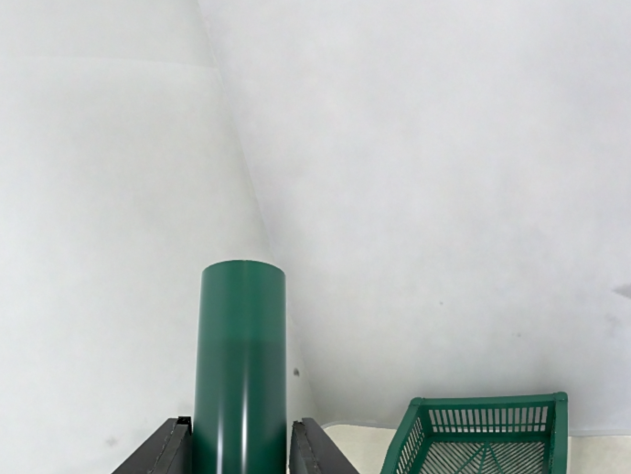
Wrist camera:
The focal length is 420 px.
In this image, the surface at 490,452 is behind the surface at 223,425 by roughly 0.436 meters.
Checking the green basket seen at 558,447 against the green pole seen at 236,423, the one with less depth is the green pole.
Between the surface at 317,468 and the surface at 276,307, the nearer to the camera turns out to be the surface at 317,468.
